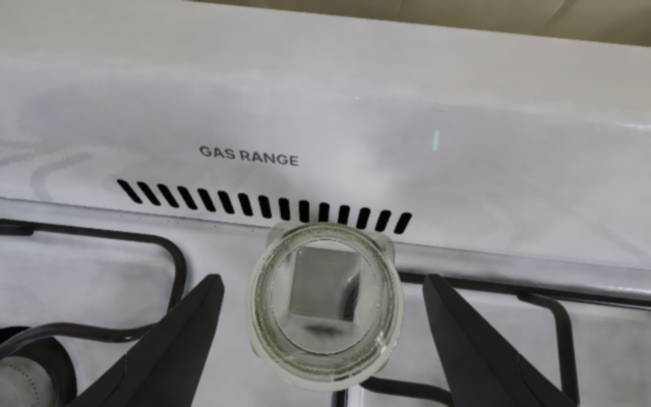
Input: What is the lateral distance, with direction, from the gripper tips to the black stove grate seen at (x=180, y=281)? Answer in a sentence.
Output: Centering the tool tip on the black stove grate seen at (x=180, y=281) calls for a sideways translation of 0.093 m to the left.
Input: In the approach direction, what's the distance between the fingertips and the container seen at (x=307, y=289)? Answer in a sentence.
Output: Depth-wise, along the approach, the container seen at (x=307, y=289) lies in front of the fingers by 0.033 m.
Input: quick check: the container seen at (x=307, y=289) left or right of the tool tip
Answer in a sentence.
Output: For alignment with the container seen at (x=307, y=289), the direction of travel is left.
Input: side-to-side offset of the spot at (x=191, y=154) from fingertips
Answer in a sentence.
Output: Measured sideways from the fingers, the position of the spot at (x=191, y=154) is 0.060 m to the left.
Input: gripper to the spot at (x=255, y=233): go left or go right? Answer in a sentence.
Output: In the photo, the spot at (x=255, y=233) is found to the left of the gripper.
